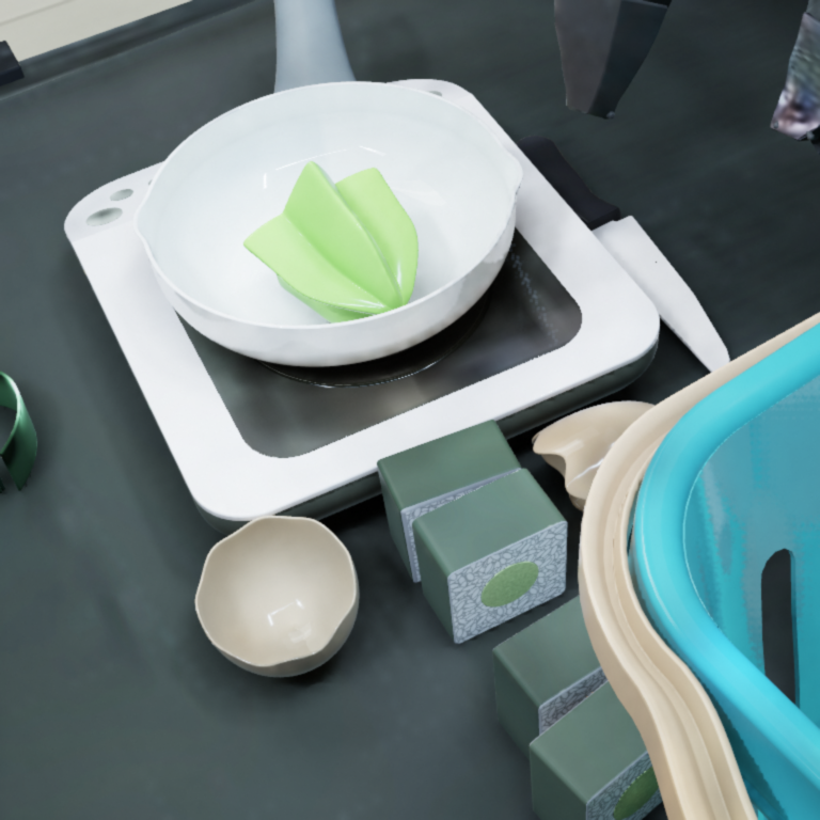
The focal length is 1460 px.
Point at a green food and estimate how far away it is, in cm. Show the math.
Pixel: (324, 223)
Edges: (289, 195), (412, 294)
Size in the image = √((412 − 289)² + (294 − 195)²) = 158 px
Physical size ≈ 4.8 cm
Distance from the camera = focal length × physical size ÷ size in the image = 1460 × 4.8 ÷ 158 = 44.4 cm
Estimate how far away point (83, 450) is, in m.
0.481
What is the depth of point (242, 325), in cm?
42.0
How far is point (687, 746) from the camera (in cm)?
25.1
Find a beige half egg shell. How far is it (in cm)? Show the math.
Pixel: (267, 570)
Edges: (211, 641), (349, 552)
Size in the image = √((349 − 211)² + (641 − 552)²) = 164 px
Physical size ≈ 4.5 cm
Distance from the camera = focal length × physical size ÷ size in the image = 1460 × 4.5 ÷ 164 = 40.1 cm
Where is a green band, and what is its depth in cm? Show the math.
Pixel: (24, 450)
Edges: (18, 390), (18, 490)
Size in the image = 490 − 390 = 100 px
Physical size ≈ 3.2 cm
Distance from the camera = focal length × physical size ÷ size in the image = 1460 × 3.2 ÷ 100 = 46.7 cm
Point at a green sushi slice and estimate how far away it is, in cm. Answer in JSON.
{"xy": [506, 526], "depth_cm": 39.8}
